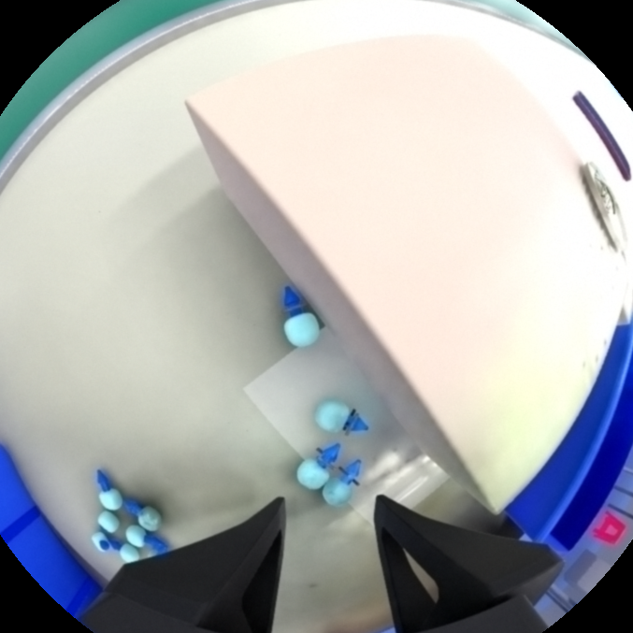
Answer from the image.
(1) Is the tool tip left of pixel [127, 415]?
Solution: no
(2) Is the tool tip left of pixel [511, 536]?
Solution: yes
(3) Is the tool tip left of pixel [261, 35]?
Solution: no
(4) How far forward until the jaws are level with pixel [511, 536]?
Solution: ~3.1 cm
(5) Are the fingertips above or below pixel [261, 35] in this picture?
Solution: below
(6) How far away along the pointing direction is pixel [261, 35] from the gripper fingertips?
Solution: ~1.2 cm
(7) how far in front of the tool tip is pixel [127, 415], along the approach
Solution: ~0.6 cm
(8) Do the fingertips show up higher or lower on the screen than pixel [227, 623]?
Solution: higher
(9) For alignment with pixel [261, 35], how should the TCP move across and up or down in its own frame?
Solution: left 4.6 cm; up 28.6 cm
